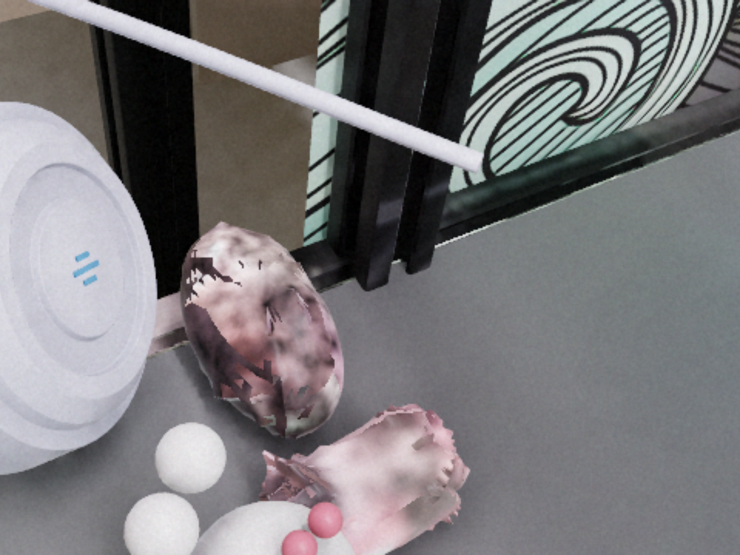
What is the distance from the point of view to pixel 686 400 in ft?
1.163

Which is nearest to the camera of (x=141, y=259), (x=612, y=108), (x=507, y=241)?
(x=141, y=259)

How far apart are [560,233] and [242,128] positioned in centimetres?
112.3

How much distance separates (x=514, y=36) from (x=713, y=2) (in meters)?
0.101

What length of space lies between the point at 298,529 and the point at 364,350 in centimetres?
13.3

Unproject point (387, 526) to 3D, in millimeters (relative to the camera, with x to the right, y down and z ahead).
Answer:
(5, 69, 286)

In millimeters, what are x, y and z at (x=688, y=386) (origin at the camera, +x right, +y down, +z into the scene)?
(111, 38, 358)

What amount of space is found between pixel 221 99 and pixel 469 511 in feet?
4.106

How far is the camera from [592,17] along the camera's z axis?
369mm

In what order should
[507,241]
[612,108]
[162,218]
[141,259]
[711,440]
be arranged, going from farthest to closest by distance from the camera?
[162,218]
[612,108]
[507,241]
[711,440]
[141,259]

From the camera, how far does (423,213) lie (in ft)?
1.140

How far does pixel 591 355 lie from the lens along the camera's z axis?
36.2 cm

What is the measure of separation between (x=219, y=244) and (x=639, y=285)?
15.9 centimetres

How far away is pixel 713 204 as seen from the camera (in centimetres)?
41.2

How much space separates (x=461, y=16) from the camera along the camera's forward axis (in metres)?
0.281

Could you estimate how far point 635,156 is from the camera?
0.432 metres

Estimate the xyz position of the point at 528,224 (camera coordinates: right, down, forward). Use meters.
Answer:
(0.061, -0.021, 0.396)

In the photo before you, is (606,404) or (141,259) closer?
(141,259)

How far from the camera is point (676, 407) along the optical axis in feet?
1.155

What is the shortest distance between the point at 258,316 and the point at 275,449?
47mm

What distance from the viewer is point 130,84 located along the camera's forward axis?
511 mm

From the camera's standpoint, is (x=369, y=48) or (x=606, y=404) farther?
(x=606, y=404)

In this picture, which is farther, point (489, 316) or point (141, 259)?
point (489, 316)
